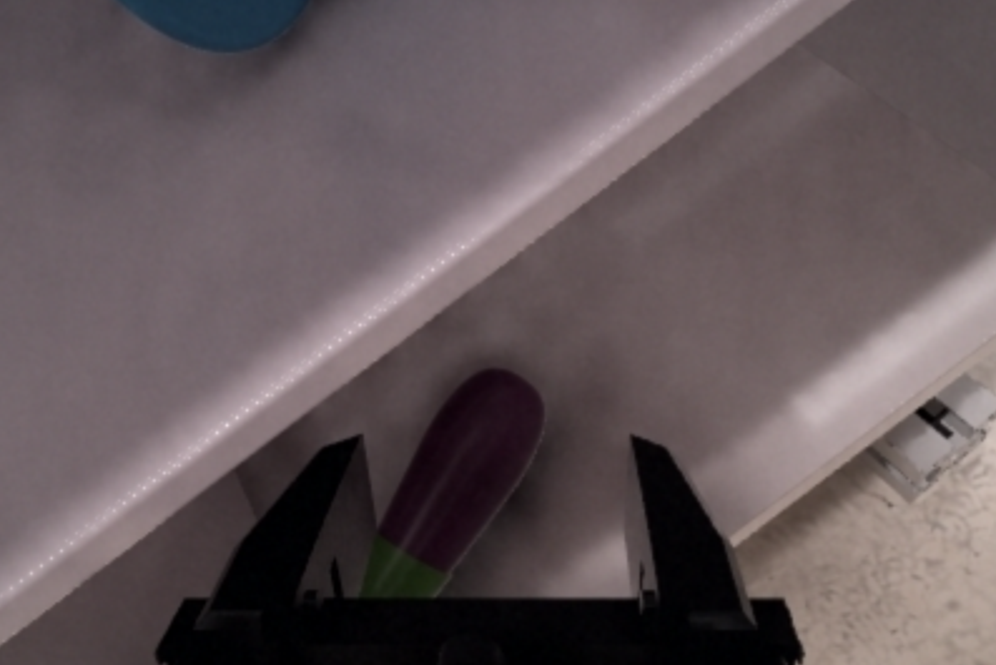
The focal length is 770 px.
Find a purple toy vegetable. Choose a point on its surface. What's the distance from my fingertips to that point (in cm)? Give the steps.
Where the fingertips would meet: pixel (498, 481), depth ≈ 16.5 cm
Purple toy vegetable: pixel (480, 475), depth ≈ 20.2 cm
Ahead = object depth - fingertip depth = 20.2 - 16.5 = 3.7 cm
Right of the fingertips ≈ -0.7 cm
Down from the fingertips ≈ 0.2 cm
Straight-line distance = √(ahead² + right² + down²) = √(3.7² + (-0.7)² + 0.2²) = 3.8 cm
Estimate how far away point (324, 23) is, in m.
0.095
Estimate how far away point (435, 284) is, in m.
0.076
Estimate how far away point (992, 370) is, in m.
0.311
